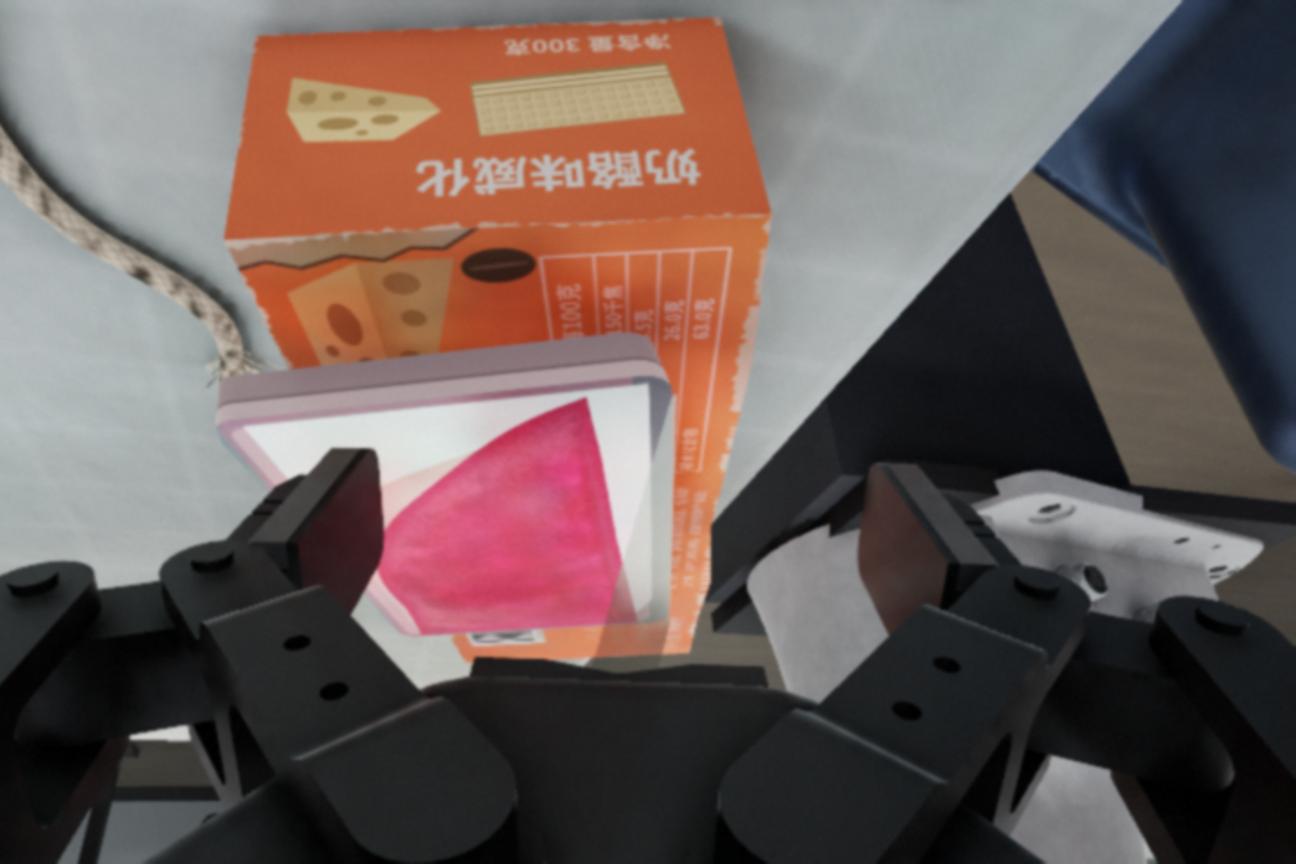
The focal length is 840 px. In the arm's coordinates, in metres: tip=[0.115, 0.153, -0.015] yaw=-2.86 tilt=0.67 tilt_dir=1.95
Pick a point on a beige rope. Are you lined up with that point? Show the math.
Beige rope: pixel (87, 233)
Where the gripper would land if lowered straight down: (618, 448)
Error right in the image ≈ -0.115 m
Error up in the image ≈ 0.002 m
Image right, in the arm's axes = (cos(yaw), sin(yaw)) = (cos(-2.86), sin(-2.86)) = (-0.961, -0.278)
Image up, in the arm's axes = (-sin(yaw), cos(yaw)) = (0.278, -0.961)
Move = error right × image right + error up × image up = -0.115 × (-0.961, -0.278) + 0.002 × (0.278, -0.961) = (0.111, 0.030) m
Goal = tip + move = (0.115, 0.153) + (0.111, 0.030) = (0.226, 0.183) m
Length of the move = √(0.111² + 0.030²) = 0.115 m
Lined up (within 0.02 m)? 0.115 ≥ 0.02, so no
